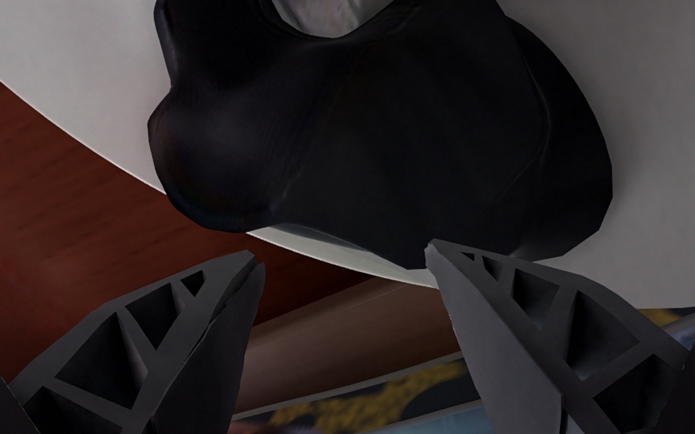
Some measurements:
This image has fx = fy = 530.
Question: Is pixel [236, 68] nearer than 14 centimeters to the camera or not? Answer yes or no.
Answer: no

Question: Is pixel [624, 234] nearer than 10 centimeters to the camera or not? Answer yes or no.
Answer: no

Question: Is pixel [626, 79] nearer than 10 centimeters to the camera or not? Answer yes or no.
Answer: no

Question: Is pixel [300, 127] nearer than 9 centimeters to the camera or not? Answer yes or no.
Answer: no

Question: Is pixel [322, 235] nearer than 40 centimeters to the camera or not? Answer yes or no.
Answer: yes

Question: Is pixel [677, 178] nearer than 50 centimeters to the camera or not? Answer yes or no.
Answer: yes

